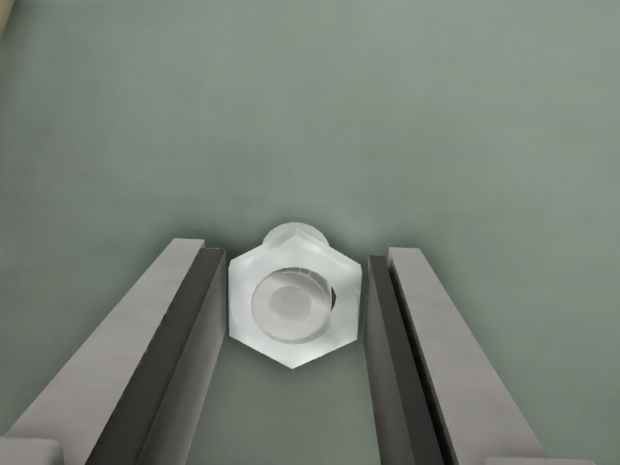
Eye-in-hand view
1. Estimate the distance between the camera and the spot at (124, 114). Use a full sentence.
The camera is separated from the spot at (124, 114) by 0.087 metres.
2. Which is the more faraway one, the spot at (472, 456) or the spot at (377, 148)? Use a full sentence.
Of the spot at (472, 456) and the spot at (377, 148), the one with the larger depth is the spot at (377, 148).
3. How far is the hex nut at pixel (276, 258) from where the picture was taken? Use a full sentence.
The hex nut at pixel (276, 258) is at a depth of 0.075 metres.
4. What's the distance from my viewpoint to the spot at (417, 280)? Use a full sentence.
From the lens, the spot at (417, 280) is about 0.070 metres away.
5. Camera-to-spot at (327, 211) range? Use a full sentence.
Seen from the camera, the spot at (327, 211) lies at a depth of 0.092 metres.
